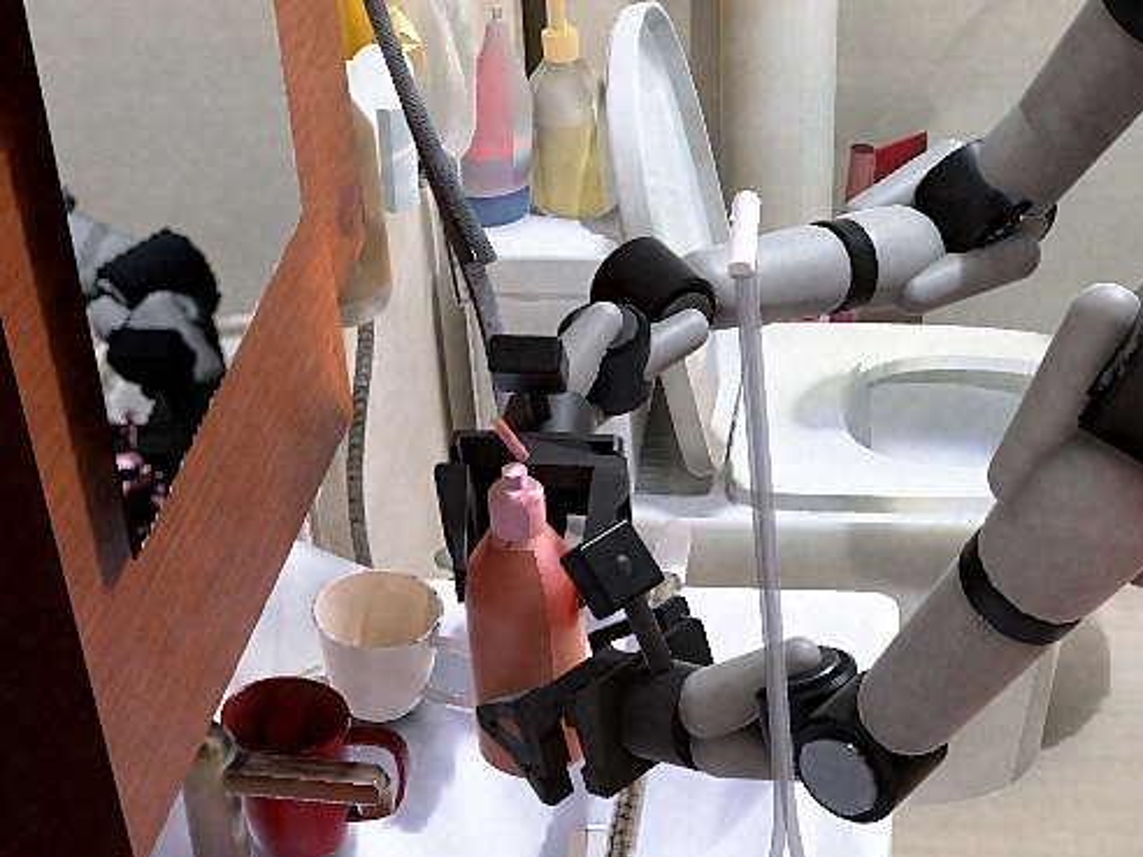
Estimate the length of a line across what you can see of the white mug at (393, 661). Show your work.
Physical size ≈ 10.1 cm
Opposite edges: (384, 569), (399, 717)
Size in pixels = √((399 - 384)² + (717 - 569)²) = 149 px
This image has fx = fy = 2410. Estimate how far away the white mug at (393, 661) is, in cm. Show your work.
Depth = focal length × physical size / size in pixels = 2410 × 10.1 / 149 = 163.4 cm
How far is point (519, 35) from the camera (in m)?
2.843
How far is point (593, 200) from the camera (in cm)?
235.9
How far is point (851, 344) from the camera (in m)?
2.697
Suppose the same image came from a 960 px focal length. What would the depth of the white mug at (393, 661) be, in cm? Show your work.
Depth = focal length × physical size / size in pixels = 960 × 10.1 / 149 = 65.1 cm
